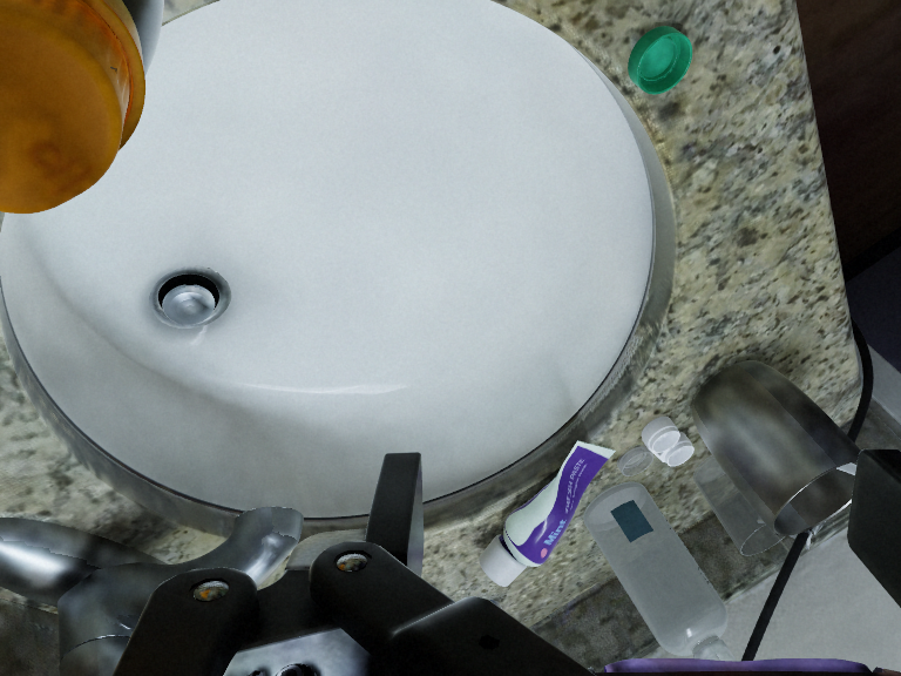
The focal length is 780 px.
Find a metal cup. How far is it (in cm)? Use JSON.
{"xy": [791, 461], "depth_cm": 51.9}
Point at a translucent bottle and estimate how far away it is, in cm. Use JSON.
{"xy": [668, 589], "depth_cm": 58.1}
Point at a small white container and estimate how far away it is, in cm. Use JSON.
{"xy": [659, 437], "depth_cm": 58.9}
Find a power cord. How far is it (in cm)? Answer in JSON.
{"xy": [793, 559], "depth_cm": 62.2}
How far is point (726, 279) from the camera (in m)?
0.515
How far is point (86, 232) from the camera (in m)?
0.487
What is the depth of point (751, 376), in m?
0.568
